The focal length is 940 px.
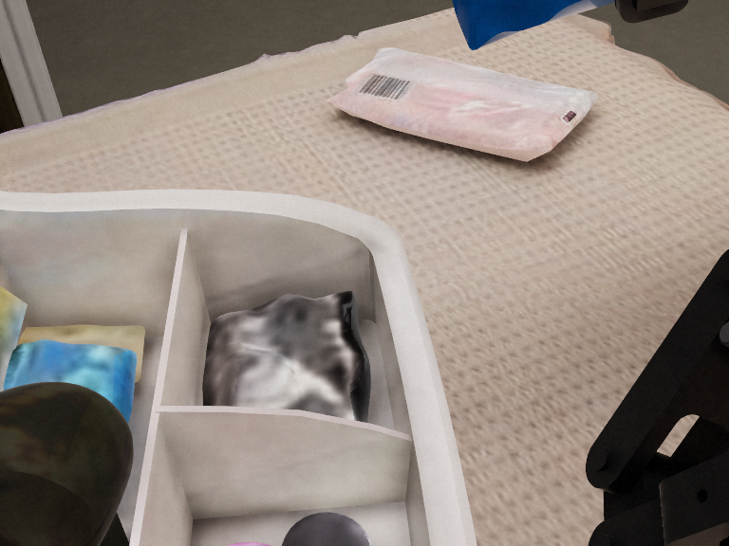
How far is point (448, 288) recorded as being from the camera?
532 mm

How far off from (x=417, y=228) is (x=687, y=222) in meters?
0.16

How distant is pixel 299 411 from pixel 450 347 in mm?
324

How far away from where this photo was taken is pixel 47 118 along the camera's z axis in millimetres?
1182

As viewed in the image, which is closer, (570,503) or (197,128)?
(570,503)

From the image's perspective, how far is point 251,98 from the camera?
71.4 centimetres

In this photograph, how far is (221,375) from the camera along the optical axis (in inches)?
8.26

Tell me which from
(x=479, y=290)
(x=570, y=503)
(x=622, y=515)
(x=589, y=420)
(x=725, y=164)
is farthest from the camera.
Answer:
(x=725, y=164)

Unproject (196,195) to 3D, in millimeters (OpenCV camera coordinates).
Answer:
(-39, -18, 216)

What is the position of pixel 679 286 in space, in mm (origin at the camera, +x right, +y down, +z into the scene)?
(174, 8, 518)

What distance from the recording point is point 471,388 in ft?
1.55

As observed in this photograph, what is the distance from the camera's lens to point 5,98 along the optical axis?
112.5 cm

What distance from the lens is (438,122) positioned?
62.9cm

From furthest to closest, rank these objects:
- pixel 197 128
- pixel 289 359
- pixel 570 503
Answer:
pixel 197 128 > pixel 570 503 > pixel 289 359

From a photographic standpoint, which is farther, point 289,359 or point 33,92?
point 33,92

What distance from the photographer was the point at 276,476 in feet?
0.62

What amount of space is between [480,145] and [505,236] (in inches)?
3.26

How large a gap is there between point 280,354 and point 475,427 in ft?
0.85

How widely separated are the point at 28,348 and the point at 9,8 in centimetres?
100.1

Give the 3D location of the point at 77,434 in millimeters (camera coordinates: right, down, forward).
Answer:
(-46, 26, 150)

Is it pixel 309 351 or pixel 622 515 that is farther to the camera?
pixel 309 351

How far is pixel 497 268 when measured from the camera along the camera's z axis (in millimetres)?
542

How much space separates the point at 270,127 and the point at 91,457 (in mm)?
547
